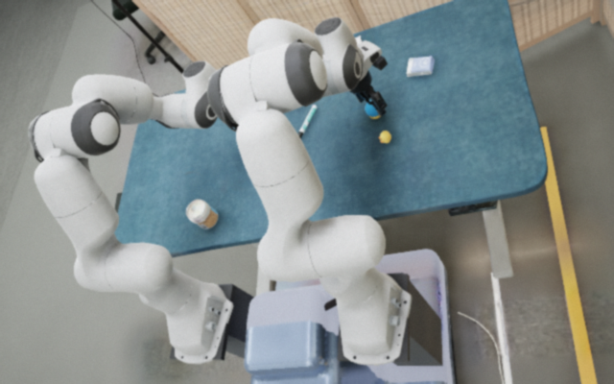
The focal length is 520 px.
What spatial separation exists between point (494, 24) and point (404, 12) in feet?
2.401

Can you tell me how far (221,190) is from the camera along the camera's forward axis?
1668 millimetres

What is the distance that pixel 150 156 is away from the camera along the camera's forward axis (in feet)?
6.243

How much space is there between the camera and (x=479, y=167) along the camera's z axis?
1.321 meters

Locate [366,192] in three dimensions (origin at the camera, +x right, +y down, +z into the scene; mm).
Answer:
(163, 1, 1431)

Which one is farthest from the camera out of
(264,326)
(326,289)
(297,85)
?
(264,326)

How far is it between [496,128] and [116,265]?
99.4cm

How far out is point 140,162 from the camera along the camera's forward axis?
6.261 feet

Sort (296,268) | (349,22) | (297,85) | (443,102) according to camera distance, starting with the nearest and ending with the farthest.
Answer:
(297,85) → (296,268) → (443,102) → (349,22)

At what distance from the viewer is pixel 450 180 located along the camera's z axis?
4.392 ft

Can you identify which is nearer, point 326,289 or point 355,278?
point 355,278

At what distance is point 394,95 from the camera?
5.075 ft

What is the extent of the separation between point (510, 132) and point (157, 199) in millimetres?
1140

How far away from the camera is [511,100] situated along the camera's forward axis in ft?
4.498

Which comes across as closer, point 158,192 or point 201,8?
point 158,192

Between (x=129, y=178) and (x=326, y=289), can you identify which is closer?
(x=326, y=289)

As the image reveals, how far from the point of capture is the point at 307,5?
232.6cm

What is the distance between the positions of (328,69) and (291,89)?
15.86 inches

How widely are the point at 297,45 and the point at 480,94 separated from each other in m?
0.747

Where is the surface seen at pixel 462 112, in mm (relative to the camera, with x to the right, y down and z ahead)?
(426, -216, 1418)

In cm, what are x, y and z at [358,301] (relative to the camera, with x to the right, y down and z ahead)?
(11.0, 23.6, 111.2)

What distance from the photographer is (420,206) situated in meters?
1.339

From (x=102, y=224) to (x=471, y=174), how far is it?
0.889 meters
